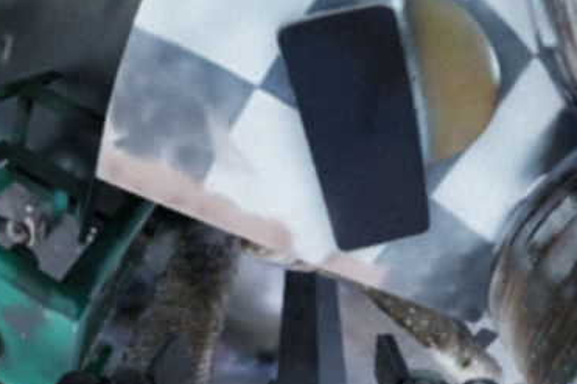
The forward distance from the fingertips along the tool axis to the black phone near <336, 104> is 2.5 inches.
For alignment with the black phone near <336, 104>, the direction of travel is right.
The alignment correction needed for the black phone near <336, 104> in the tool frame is 1.2 inches to the right and 4.8 inches up.
